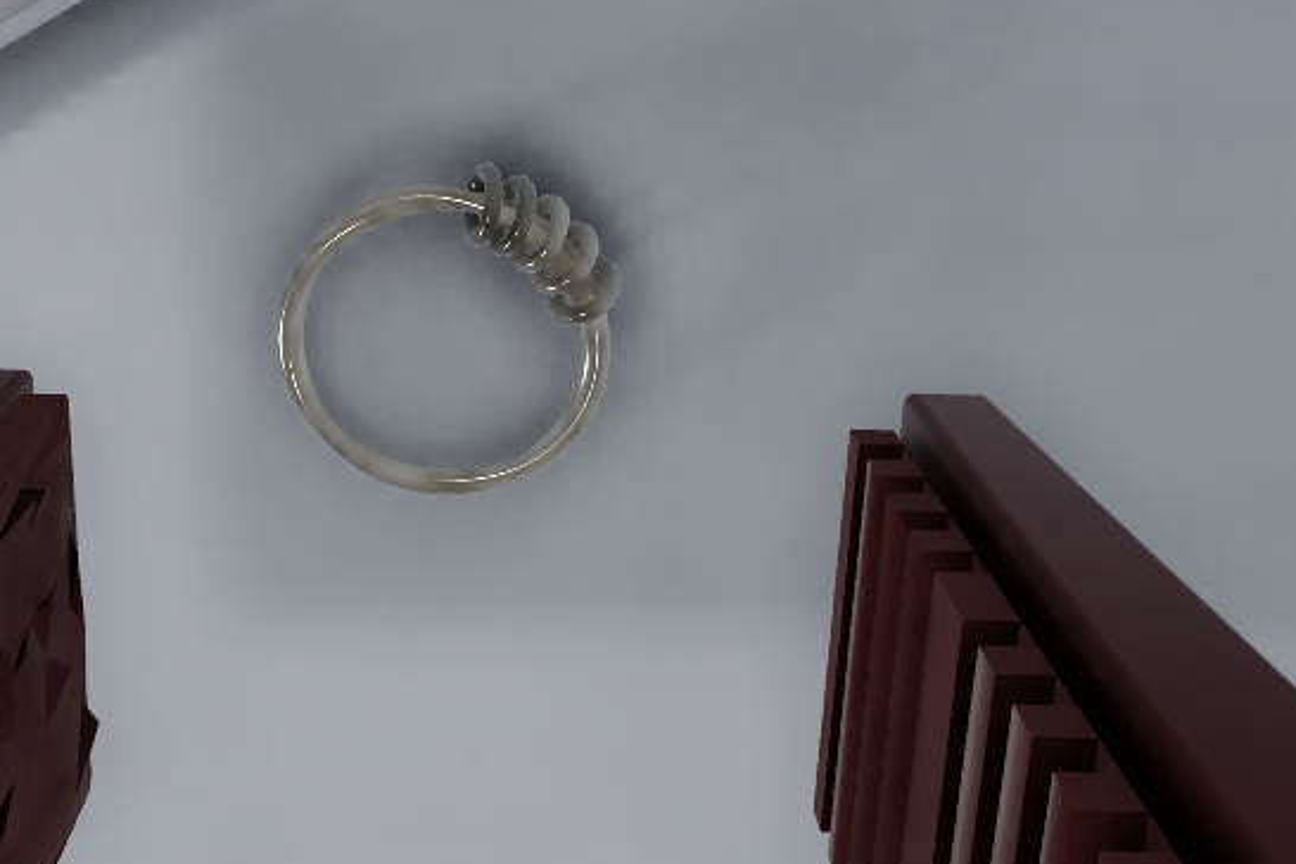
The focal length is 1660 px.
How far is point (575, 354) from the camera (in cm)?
11.8
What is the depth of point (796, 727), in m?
0.13
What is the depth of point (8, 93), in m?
0.11
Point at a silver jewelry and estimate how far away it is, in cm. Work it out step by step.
Position in the image: (492, 217)
Edges: (339, 215), (569, 445)
Size in the image = √((569 - 339)² + (445 - 215)²) = 325 px
True size ≈ 2.2 cm
Distance from the camera = focal length · true size / size in the image = 1660 · 2.2 / 325 = 11.2 cm
